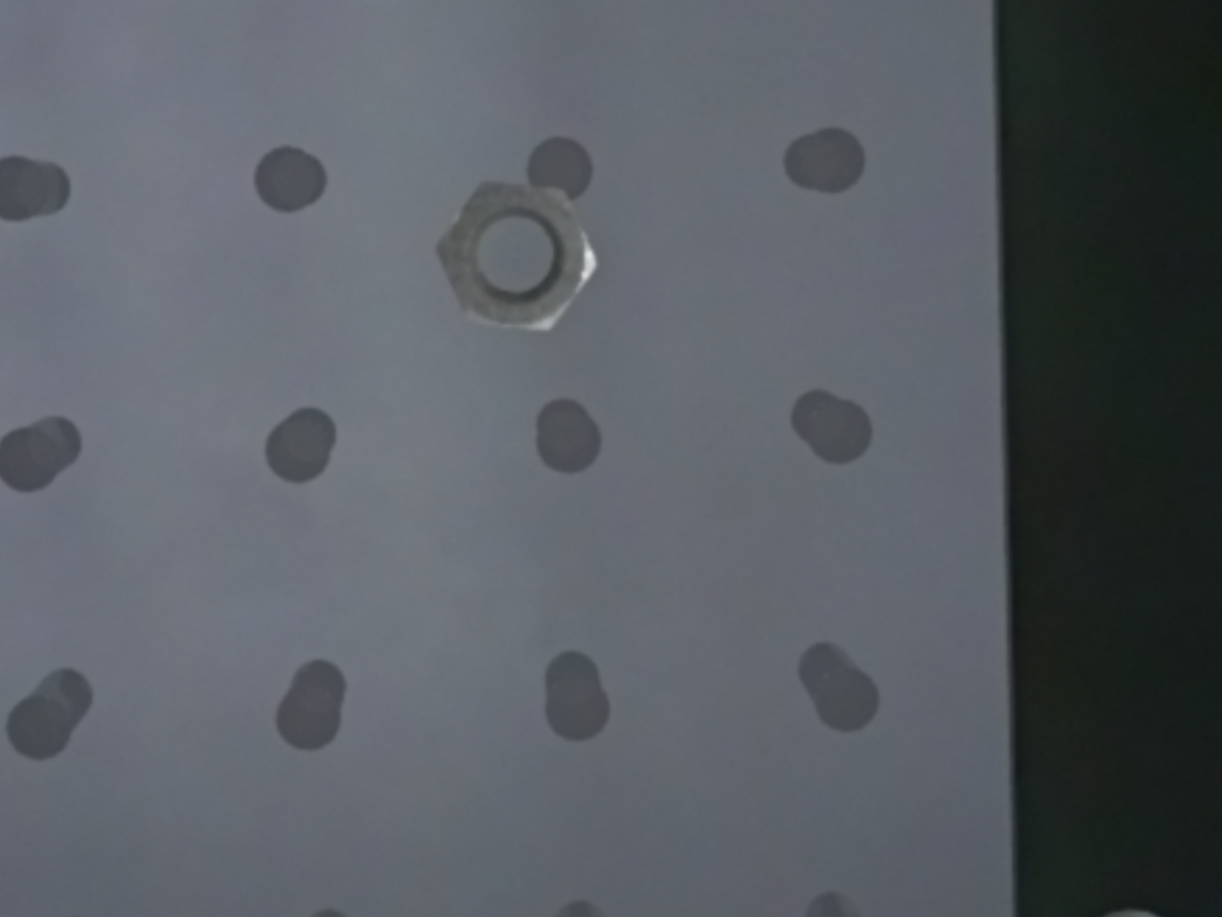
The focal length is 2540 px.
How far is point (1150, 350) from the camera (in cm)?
23.1
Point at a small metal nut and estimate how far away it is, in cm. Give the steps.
Position in the image: (552, 219)
Edges: (436, 247), (595, 264)
Apparent size = √((595 - 436)² + (264 - 247)²) = 160 px
Real size ≈ 1.4 cm
Distance from the camera = focal length × real size / apparent size = 2540 × 1.4 / 160 = 22.2 cm
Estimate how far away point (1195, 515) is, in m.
0.232
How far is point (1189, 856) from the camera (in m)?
0.234
